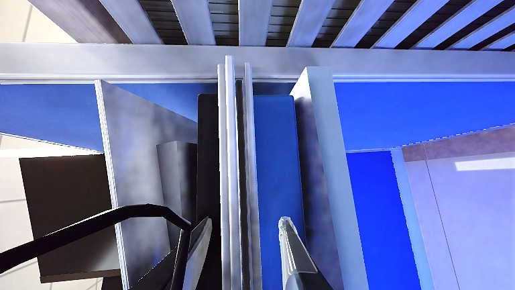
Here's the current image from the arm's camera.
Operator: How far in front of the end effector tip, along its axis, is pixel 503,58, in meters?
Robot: Around 0.154 m forward.
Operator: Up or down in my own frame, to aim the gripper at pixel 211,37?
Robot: Move up.
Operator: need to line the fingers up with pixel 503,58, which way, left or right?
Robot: That's right.
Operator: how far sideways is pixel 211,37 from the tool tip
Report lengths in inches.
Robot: Best guess: 1.5 in to the left.
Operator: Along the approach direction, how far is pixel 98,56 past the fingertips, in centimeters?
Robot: Pixel 98,56 is 8.7 cm ahead.
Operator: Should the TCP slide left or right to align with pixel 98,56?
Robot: Looks like left.
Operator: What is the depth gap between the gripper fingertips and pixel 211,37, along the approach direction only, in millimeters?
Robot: 104 mm ahead.
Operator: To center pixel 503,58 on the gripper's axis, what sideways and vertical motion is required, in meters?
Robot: Go 0.290 m to the right and 0.104 m up.
